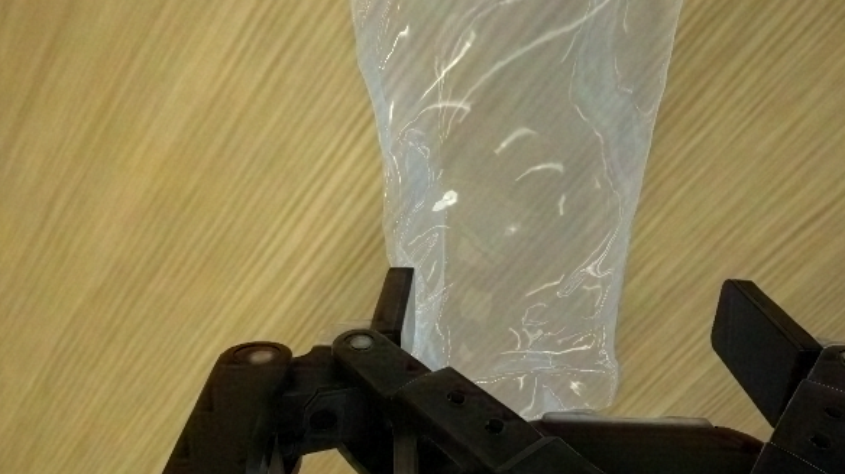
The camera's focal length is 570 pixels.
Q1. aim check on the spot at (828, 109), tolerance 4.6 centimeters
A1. No.

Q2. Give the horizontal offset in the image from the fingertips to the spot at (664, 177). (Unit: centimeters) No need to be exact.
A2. I'd say 5 centimeters right.

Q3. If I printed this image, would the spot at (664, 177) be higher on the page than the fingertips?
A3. Yes.

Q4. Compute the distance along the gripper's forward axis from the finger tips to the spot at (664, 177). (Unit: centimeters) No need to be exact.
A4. Close to 5 centimeters.

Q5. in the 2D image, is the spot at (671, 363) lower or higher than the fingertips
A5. The spot at (671, 363) is lower in the 2D image.

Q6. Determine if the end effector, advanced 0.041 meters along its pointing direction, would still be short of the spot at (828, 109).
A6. Yes.

